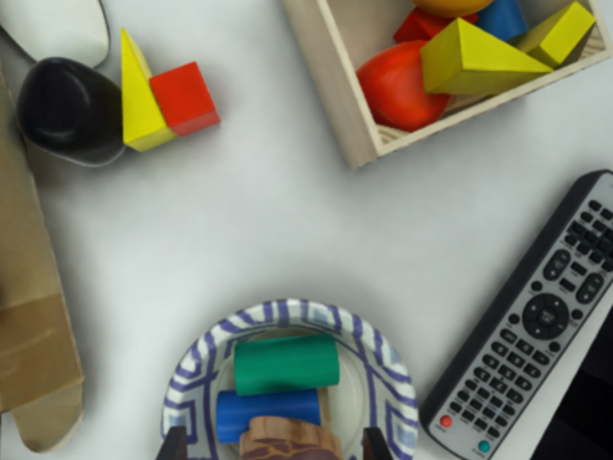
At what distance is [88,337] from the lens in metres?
0.23

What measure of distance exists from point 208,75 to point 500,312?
0.789 ft

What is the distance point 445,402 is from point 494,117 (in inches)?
7.44

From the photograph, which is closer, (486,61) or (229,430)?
(486,61)

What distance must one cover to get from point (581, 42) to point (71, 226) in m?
0.31

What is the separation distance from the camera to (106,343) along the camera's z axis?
22.7cm

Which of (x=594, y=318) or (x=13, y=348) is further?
(x=594, y=318)

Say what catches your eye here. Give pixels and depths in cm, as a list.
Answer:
- green block (299,354): 20.7 cm
- yellow wedge block (495,69): 18.2 cm
- remote control (591,253): 24.3 cm
- red block (192,111): 20.0 cm

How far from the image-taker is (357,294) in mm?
247

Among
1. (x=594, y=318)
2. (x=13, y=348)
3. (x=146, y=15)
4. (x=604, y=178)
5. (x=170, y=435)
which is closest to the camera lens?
(x=170, y=435)

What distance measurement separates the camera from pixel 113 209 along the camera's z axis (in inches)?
8.82

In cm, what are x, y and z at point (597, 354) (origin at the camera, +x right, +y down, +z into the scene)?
(83.6, 36.5, 112.2)

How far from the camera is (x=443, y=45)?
0.607 ft

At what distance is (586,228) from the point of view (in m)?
0.24

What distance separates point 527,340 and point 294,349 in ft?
0.49

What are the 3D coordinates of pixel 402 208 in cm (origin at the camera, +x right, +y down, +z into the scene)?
(6.2, -1.4, 24.8)

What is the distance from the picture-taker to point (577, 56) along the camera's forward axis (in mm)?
194

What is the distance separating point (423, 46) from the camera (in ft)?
0.65
